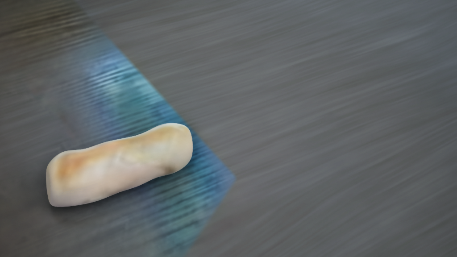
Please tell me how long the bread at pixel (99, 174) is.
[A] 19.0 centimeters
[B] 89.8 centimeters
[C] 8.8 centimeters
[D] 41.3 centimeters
[C] 8.8 centimeters
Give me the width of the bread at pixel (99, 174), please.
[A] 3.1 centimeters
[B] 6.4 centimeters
[A] 3.1 centimeters
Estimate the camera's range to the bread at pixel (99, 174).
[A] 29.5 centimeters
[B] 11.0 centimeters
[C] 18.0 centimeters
[A] 29.5 centimeters
